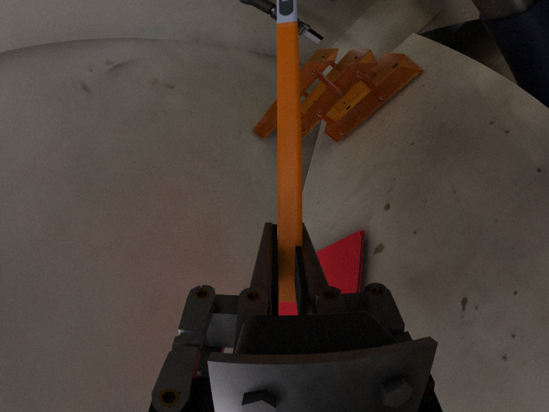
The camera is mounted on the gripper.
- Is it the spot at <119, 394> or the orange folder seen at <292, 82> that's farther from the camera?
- The spot at <119, 394>, it's more distant.
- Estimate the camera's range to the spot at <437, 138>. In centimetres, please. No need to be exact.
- The spot at <437, 138> sits about 35 centimetres away.
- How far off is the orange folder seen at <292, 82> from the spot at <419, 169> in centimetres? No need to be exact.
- Around 32 centimetres, point to point.
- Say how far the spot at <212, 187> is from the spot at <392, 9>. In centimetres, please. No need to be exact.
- They're about 164 centimetres apart.
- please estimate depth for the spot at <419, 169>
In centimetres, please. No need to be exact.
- The camera is 36 centimetres from the spot at <419, 169>.
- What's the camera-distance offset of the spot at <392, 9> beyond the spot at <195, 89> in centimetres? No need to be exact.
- It's 40 centimetres deeper.
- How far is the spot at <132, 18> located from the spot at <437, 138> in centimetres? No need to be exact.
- Around 99 centimetres.
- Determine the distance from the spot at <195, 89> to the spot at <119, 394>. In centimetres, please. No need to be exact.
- roughly 84 centimetres
